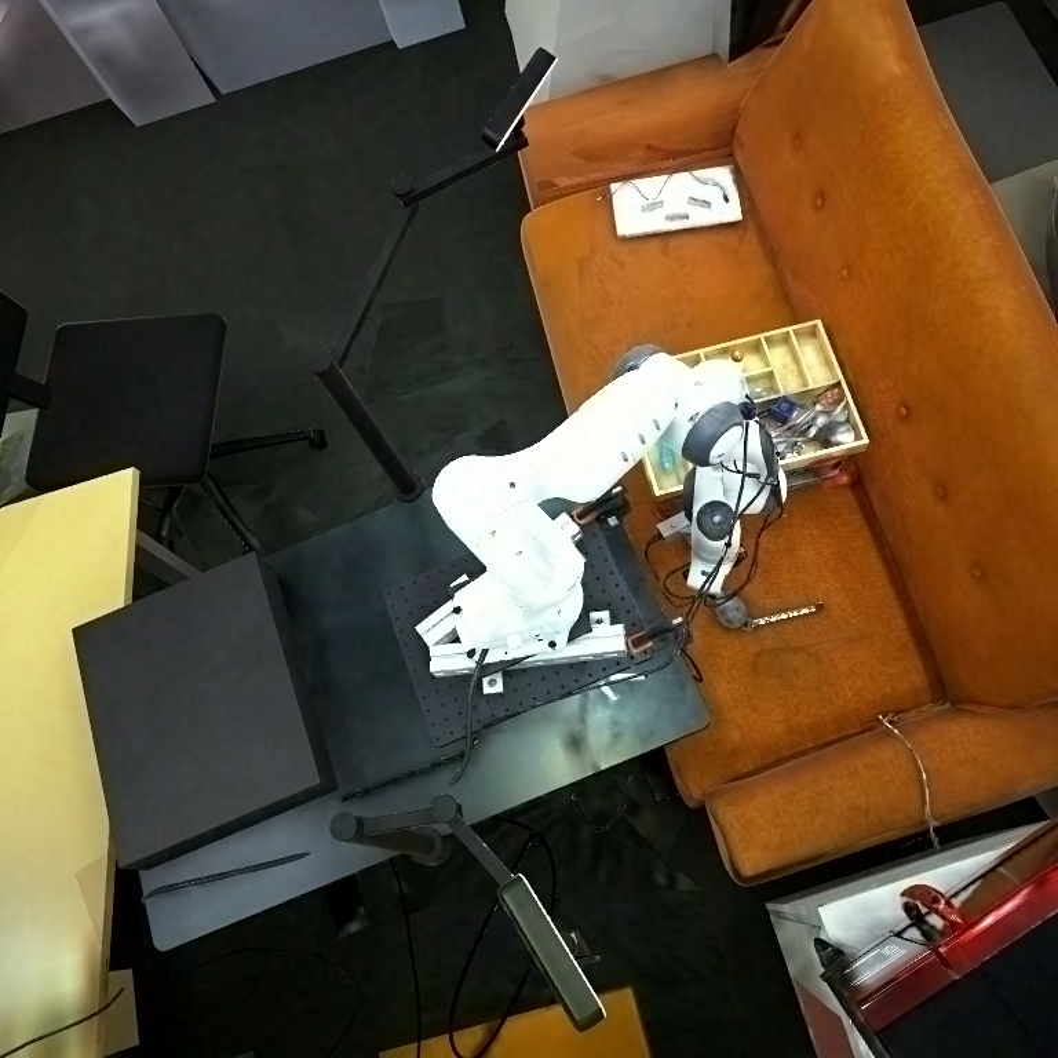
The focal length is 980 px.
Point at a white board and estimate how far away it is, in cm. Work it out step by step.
Location: (688, 205)
Edges: (613, 210), (738, 192)
Size in pixels = √((738 - 613)² + (210 - 192)²) = 126 px
Physical size ≈ 30.6 cm
Distance from the camera = focal length · physical size / size in pixels = 980 · 30.6 / 126 = 238.0 cm
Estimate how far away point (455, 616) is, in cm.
167.1
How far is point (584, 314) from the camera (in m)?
2.355
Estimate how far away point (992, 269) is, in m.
1.787
